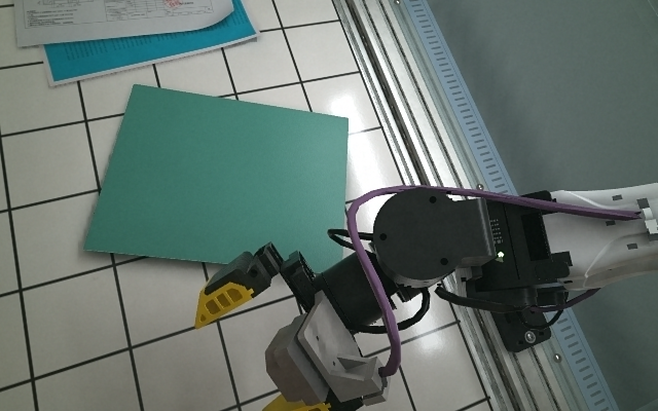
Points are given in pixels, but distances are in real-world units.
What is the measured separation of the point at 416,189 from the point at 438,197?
1.4 centimetres

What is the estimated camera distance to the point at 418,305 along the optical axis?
0.54 metres

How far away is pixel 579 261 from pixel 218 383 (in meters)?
0.40

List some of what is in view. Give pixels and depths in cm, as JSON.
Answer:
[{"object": "blue document", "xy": [82, 62], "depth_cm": 55.2}]

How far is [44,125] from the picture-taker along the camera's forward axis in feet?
1.70

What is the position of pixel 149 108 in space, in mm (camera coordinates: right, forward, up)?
(-246, 546, 133)

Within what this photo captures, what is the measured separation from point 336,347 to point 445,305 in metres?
0.33

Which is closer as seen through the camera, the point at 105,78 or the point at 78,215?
the point at 78,215

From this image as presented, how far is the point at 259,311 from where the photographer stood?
49.9cm

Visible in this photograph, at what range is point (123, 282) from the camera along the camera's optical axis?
0.48 metres

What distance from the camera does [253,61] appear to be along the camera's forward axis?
604 mm

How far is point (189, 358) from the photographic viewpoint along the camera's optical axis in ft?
1.54

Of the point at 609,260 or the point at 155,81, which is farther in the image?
the point at 155,81

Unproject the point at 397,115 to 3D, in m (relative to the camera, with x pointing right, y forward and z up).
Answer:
(0.111, 0.648, 0.146)

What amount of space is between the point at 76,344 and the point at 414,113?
1.799 ft

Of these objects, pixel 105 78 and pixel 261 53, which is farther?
pixel 261 53

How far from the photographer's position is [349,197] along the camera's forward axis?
56.6 cm

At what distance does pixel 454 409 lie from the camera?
506 mm
